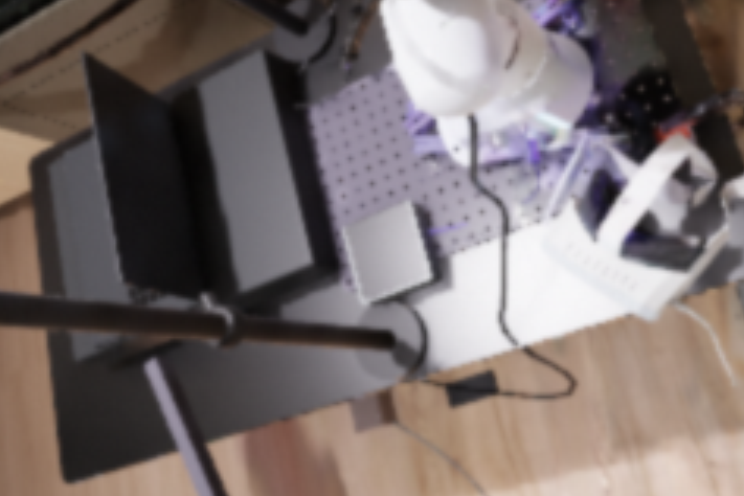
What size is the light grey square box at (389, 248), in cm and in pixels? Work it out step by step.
True span ≈ 12.4 cm
Edges: (378, 210), (403, 294)
Span in the image = √((403 − 378)² + (294 − 210)²) = 88 px
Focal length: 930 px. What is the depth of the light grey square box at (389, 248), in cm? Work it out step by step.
Depth = focal length × true span ÷ span in the image = 930 × 12.4 ÷ 88 = 131.0 cm
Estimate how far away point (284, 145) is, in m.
1.377
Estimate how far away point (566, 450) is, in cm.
188.9
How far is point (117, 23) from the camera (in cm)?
175.7
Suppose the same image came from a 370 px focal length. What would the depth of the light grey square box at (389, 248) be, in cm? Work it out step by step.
Depth = focal length × true span ÷ span in the image = 370 × 12.4 ÷ 88 = 52.1 cm
